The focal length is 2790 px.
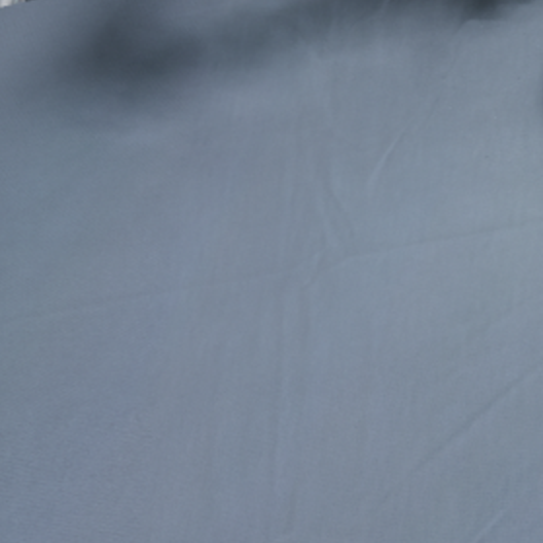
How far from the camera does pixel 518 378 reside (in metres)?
2.451

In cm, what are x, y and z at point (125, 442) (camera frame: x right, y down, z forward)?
(-13.3, 15.6, 256.7)

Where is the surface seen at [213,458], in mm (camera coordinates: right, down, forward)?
(-52, 168, 2518)

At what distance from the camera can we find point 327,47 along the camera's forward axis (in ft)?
9.176

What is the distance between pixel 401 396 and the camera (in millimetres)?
2485

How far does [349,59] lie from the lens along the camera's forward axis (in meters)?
2.775

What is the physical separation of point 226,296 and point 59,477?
0.765 ft

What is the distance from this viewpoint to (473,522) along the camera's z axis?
2372 mm

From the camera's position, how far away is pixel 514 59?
8.838ft

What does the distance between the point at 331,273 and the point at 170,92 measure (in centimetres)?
33.6

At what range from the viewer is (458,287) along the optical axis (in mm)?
2540

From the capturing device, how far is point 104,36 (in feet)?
9.606

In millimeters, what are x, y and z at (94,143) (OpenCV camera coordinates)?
(-179, -130, 2831)

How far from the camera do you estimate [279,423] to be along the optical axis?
8.255ft
